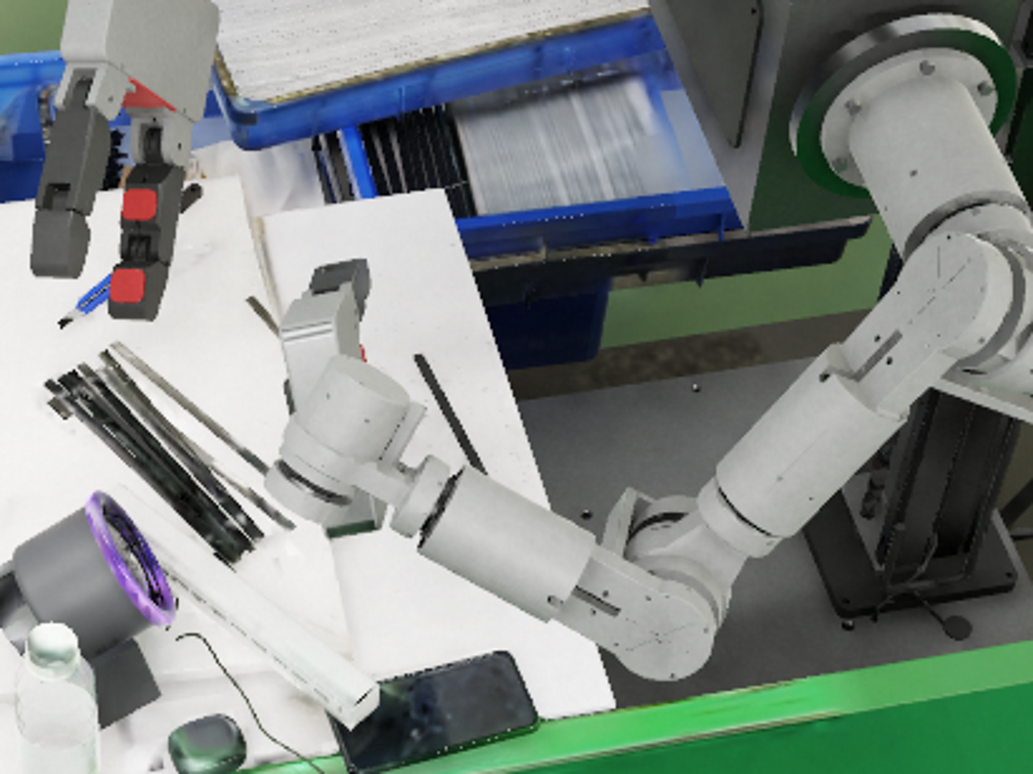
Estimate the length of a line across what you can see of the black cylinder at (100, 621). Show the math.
Physical size ≈ 16.9 cm
Edge pixels: (37, 535), (156, 698)
Size in pixels = √((156 - 37)² + (698 - 535)²) = 202 px
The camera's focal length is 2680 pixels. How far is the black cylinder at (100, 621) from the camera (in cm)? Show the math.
Distance = focal length · physical size / size in pixels = 2680 · 16.9 / 202 = 224.2 cm
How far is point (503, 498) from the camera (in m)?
1.886
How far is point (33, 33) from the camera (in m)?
3.826
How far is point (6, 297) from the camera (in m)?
2.454
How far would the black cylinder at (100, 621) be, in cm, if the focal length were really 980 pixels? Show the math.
Distance = focal length · physical size / size in pixels = 980 · 16.9 / 202 = 82.0 cm
